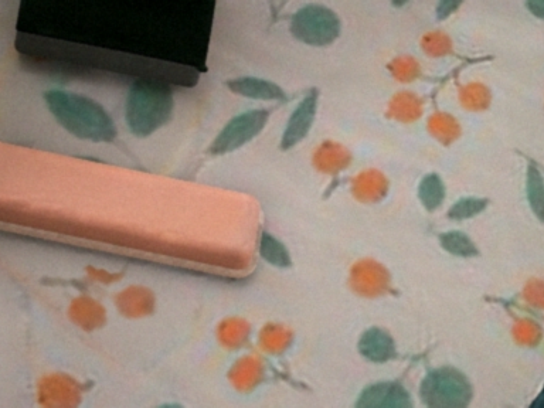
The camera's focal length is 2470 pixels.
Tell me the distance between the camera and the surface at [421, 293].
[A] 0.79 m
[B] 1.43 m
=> [B] 1.43 m
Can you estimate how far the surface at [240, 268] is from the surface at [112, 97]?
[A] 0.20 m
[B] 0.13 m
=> [B] 0.13 m
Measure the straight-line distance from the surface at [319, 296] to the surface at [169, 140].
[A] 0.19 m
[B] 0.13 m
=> [B] 0.13 m
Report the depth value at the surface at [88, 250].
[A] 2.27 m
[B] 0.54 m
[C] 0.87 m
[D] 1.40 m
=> [D] 1.40 m
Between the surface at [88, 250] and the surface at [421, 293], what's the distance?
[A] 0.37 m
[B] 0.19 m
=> [B] 0.19 m
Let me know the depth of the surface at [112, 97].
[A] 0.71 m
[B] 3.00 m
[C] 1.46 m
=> [C] 1.46 m
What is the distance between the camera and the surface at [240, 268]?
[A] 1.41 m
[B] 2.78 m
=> [A] 1.41 m
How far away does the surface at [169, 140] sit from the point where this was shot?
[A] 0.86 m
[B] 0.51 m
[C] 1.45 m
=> [C] 1.45 m
